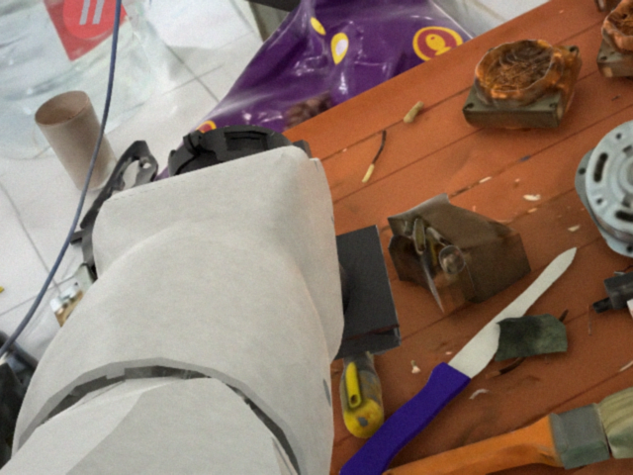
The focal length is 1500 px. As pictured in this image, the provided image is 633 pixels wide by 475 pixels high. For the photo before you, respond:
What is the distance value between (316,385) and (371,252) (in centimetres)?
38.1

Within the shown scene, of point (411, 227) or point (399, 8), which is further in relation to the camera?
point (399, 8)

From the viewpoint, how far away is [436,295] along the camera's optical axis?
1.021 metres

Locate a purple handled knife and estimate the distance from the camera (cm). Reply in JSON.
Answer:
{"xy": [383, 451], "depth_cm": 93.3}

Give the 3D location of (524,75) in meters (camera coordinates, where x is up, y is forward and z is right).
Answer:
(0.125, 1.161, 0.161)

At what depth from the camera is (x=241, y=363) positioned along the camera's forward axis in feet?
1.523

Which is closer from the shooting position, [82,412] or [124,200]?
[82,412]

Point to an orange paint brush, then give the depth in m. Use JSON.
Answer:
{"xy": [630, 434], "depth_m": 0.866}

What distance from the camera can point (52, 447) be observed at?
37.9cm

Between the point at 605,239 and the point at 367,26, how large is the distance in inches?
35.68

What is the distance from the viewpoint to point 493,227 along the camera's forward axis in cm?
102.2

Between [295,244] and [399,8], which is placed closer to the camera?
[295,244]

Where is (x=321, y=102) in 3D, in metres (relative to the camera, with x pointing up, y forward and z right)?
(0.163, 1.815, 0.007)

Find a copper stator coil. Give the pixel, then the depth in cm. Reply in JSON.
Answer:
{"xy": [514, 81], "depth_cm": 115.3}

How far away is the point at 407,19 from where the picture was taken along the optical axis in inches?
73.80

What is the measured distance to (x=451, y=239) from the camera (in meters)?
1.008

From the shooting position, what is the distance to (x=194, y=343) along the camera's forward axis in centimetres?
46.3

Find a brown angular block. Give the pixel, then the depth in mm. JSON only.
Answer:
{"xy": [421, 251], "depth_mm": 1031}

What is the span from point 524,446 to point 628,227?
0.173 metres

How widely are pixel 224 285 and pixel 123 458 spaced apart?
155 millimetres

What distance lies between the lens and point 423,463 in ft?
2.994
